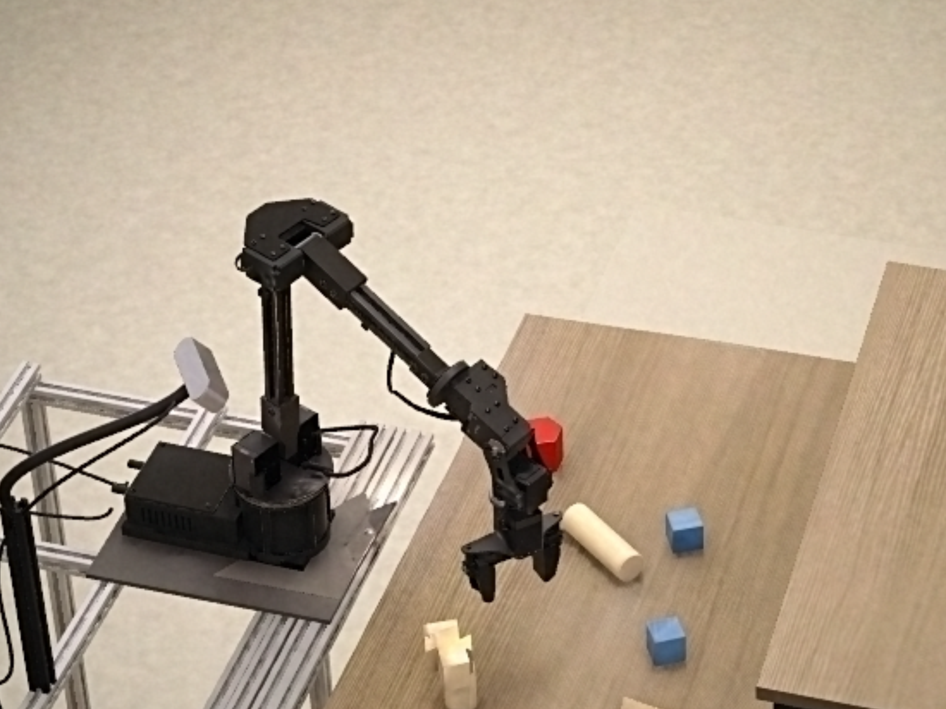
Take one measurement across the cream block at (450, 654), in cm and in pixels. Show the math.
Actual span ≈ 4.2 cm
Opposite edges: (426, 657), (472, 653)
Apparent span = √((472 − 426)² + (657 − 653)²) = 46 px
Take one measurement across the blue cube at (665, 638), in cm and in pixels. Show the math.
Actual span ≈ 4.2 cm
Opposite edges: (661, 619), (670, 663)
Apparent span = √((670 − 661)² + (663 − 619)²) = 45 px
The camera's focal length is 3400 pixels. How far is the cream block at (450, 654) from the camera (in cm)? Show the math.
Depth = focal length × actual span ÷ apparent span = 3400 × 4.2 ÷ 46 = 310.4 cm
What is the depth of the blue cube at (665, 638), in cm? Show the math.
Depth = focal length × actual span ÷ apparent span = 3400 × 4.2 ÷ 45 = 317.3 cm
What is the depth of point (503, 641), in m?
3.204
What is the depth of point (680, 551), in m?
3.293
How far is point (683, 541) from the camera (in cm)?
328.6
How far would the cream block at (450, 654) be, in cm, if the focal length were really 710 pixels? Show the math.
Depth = focal length × actual span ÷ apparent span = 710 × 4.2 ÷ 46 = 64.8 cm
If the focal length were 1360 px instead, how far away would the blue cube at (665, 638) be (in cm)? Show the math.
Depth = focal length × actual span ÷ apparent span = 1360 × 4.2 ÷ 45 = 126.9 cm
